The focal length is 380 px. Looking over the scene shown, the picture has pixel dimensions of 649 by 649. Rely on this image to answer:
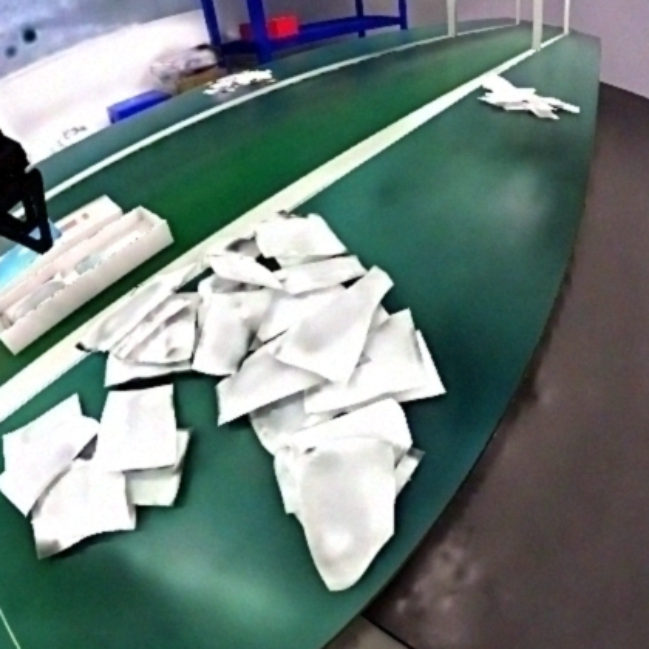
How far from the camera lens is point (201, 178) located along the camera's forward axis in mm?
530

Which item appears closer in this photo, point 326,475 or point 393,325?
point 326,475

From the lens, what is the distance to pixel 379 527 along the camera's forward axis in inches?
7.52

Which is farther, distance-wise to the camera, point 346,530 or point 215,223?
point 215,223

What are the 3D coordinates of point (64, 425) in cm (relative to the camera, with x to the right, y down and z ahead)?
(-19.3, 8.5, 23.6)

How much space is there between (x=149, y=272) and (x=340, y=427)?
28.2cm

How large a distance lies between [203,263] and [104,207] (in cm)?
19.0

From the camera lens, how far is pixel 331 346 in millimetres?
260

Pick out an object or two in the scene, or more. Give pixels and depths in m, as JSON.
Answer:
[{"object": "white packet", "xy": [23, 473], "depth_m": 0.201}, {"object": "blue leaflet", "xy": [22, 260], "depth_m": 0.273}]

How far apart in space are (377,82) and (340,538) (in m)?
0.986

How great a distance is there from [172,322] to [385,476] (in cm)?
20.7

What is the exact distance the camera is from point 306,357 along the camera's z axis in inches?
10.17

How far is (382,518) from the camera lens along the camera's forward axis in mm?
194

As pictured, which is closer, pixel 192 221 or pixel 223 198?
pixel 192 221

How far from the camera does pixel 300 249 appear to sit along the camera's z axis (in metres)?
0.358

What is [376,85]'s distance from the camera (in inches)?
32.08

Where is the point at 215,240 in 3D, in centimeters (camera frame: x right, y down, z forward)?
(-12.0, -9.3, 40.2)

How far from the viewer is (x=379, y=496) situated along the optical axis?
0.200 metres
